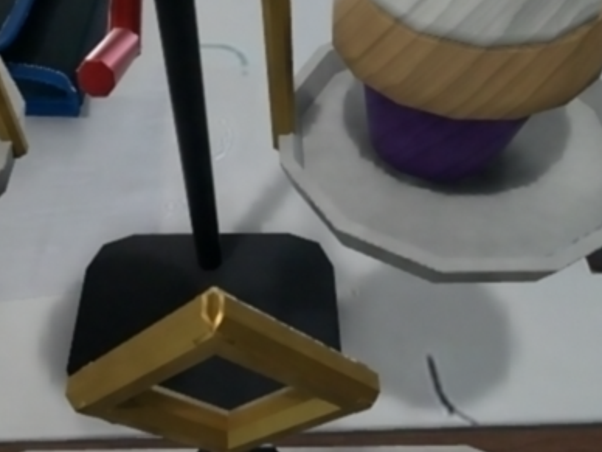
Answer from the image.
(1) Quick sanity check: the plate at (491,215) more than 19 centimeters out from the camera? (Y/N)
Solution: N
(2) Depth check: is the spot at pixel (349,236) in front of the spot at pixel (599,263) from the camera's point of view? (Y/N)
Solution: Y
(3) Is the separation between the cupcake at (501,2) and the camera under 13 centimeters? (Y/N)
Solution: Y
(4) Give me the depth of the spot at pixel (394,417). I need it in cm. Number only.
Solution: 25.1
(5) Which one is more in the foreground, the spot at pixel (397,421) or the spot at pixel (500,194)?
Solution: spot at pixel (500,194)
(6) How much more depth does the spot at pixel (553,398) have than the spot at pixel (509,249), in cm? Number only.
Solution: 14.9
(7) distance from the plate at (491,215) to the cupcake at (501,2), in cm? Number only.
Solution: 4.1
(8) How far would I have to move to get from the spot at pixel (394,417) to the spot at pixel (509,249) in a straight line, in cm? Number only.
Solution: 16.0
